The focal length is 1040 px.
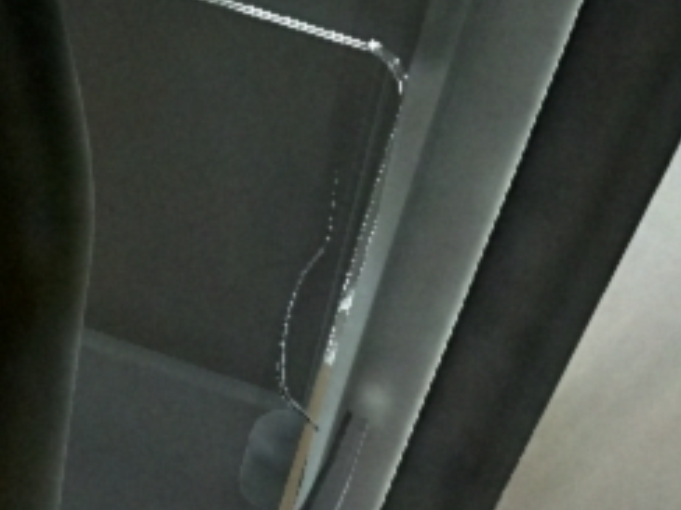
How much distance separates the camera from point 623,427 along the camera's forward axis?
4.337 feet

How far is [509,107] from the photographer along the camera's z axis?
0.509 ft

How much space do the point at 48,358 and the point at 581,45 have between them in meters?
0.11

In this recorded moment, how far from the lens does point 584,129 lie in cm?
19.6

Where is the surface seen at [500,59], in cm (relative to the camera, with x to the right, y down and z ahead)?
(2.3, -2.8, 15.1)

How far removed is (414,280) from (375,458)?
4.4 centimetres

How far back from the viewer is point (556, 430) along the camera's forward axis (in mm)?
1288

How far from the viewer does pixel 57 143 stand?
12.4cm

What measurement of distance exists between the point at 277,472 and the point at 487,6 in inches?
5.32

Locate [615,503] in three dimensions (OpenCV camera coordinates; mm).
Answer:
(316, 286, 1214)

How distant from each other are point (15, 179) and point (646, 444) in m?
1.28

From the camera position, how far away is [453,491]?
257mm

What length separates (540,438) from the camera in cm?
126.9

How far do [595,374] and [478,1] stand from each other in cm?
129.9

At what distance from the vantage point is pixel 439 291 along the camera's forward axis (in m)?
0.18

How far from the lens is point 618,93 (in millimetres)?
190

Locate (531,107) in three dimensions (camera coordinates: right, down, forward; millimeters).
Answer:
(28, -22, 155)
